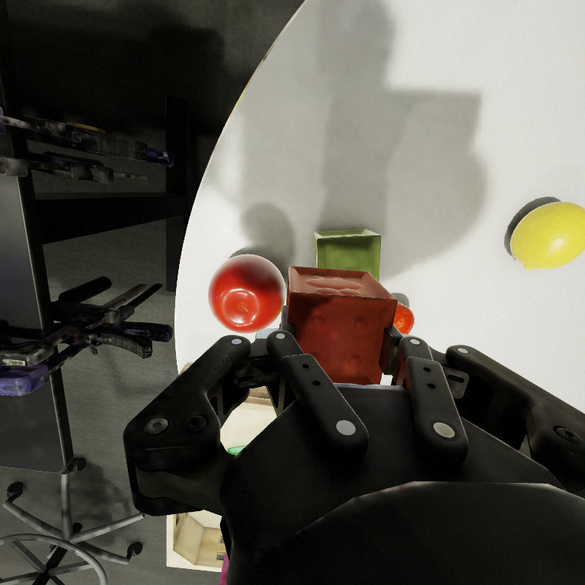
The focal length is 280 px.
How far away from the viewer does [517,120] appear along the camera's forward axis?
0.832 feet

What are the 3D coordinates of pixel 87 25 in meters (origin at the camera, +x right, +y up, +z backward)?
(-0.598, 0.778, -0.822)

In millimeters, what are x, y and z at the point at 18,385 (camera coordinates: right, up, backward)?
(-266, -90, -274)

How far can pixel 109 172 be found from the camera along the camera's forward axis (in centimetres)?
32.4

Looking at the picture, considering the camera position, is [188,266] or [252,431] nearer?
[188,266]

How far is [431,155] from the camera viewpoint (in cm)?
26.4

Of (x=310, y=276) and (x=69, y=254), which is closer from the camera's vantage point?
(x=310, y=276)

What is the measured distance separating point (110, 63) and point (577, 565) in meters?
1.238

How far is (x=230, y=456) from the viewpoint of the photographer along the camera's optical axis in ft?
0.249

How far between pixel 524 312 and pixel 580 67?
0.228 meters

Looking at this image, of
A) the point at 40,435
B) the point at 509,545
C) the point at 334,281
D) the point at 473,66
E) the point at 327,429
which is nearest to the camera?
the point at 509,545

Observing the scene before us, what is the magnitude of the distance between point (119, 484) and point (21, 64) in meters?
1.800

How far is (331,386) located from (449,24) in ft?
1.018

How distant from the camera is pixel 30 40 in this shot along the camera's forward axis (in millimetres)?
836

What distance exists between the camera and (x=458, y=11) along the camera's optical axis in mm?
228

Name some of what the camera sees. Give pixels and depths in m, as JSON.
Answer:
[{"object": "red apple", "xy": [246, 290], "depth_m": 0.237}, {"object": "swivel chair", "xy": [62, 537], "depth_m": 1.349}, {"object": "yellow lemon", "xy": [558, 242], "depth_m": 0.239}]

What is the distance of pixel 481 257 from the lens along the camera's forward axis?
29.6 centimetres

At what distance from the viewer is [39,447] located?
1.208 feet
